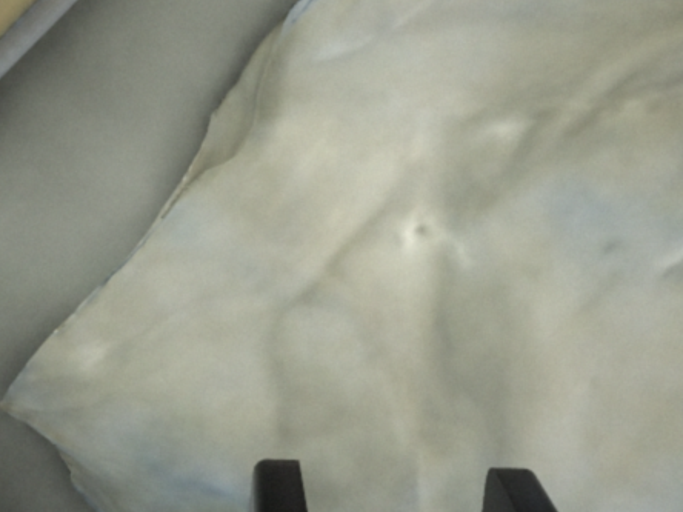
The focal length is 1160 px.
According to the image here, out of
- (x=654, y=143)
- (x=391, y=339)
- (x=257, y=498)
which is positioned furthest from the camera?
(x=391, y=339)

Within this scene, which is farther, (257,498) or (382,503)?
(382,503)

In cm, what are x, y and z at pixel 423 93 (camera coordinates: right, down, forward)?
(1.3, -2.7, 19.3)

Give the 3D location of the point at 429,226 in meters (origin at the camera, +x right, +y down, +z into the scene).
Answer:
(0.015, -0.005, 0.200)

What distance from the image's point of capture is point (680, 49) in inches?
7.22

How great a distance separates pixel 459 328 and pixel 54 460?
7.6cm

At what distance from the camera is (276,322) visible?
0.658 feet

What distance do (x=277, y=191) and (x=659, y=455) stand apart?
0.080 m

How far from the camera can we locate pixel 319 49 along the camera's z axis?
190 mm

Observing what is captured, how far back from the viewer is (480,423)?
203 millimetres

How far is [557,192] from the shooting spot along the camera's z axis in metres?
0.190

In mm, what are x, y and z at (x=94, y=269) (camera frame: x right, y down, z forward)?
(-42, 2, 197)

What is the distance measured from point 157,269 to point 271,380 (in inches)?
1.09

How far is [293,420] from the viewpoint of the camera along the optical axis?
20.4 cm

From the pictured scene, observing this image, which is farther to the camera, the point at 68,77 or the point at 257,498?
the point at 68,77

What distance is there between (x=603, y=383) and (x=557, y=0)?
64 mm

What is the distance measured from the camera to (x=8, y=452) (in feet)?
0.671

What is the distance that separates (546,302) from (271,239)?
47mm

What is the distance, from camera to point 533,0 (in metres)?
0.190

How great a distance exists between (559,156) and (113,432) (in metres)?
0.089

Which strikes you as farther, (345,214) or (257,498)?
(345,214)

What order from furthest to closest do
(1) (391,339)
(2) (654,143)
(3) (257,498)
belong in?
(1) (391,339) > (2) (654,143) > (3) (257,498)

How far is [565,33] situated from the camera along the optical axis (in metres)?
0.191
